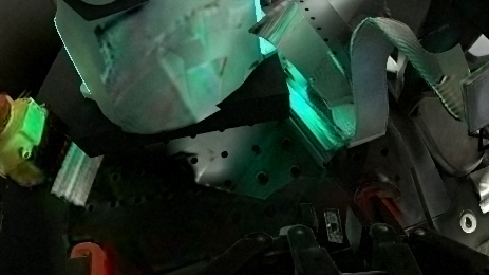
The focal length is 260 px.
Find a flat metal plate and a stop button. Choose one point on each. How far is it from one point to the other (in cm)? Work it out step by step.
Flat metal plate: at (335, 234), depth ≈ 16.7 cm
Stop button: at (37, 136), depth ≈ 19.3 cm
Gap in the image plane ≈ 29.0 cm
Depth gap = 19.3 - 16.7 = 2.6 cm
Straight-line distance = √(gap in the image plane² + depth gap²) = √(29.0² + 2.6²) = 29.1 cm
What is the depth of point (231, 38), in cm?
15.0
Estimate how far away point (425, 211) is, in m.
0.167
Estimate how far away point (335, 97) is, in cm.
18.5
